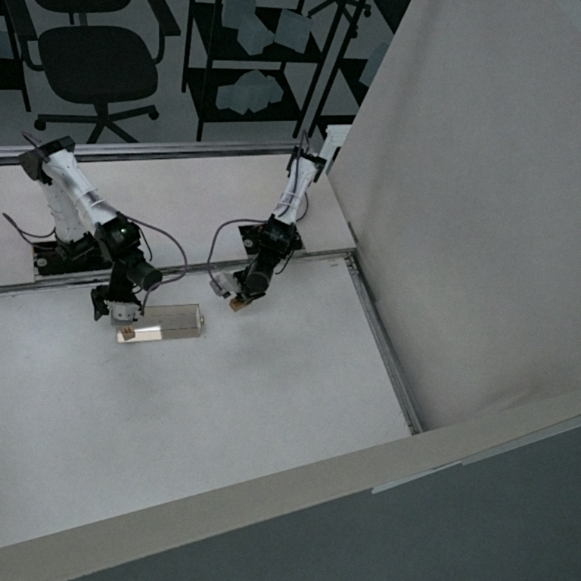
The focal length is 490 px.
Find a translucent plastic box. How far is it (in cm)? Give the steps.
Location: (177, 315)
Opposite edges: (158, 306), (161, 339)
Apparent size = √((161 − 158)² + (339 − 306)²) = 33 px
Actual size ≈ 9.1 cm
Distance = focal length × actual size / apparent size = 490 × 9.1 / 33 = 135.1 cm
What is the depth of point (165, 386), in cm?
131.5
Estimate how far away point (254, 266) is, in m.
1.19
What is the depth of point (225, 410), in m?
1.33
